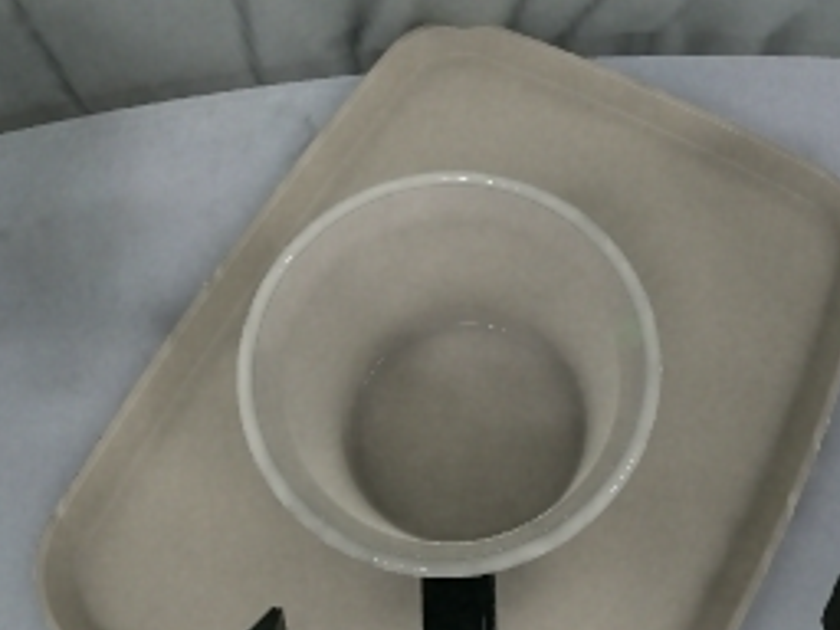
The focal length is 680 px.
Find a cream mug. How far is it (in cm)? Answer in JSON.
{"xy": [424, 385], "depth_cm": 19.0}
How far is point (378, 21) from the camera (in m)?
0.237
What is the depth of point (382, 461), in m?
0.182
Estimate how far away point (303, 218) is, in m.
0.222
